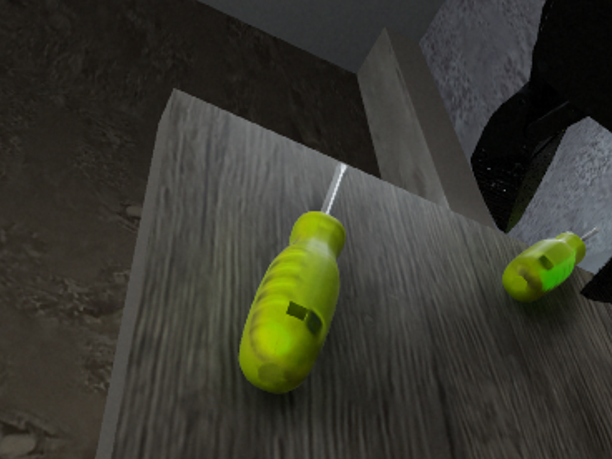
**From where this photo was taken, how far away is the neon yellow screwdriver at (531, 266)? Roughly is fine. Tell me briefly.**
About 15 inches from the camera.

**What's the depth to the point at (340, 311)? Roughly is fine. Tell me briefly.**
About 13 inches from the camera.

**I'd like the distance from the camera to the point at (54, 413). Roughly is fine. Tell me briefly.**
48 inches, roughly.

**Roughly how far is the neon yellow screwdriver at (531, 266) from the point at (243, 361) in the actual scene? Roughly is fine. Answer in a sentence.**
The distance is about 7 inches.

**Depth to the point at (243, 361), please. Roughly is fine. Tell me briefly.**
10 inches from the camera.

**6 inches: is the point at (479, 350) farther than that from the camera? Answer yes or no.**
Yes.

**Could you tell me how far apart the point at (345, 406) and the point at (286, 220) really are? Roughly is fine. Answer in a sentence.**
They're about 4 inches apart.

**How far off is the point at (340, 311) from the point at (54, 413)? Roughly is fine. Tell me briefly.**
About 39 inches.

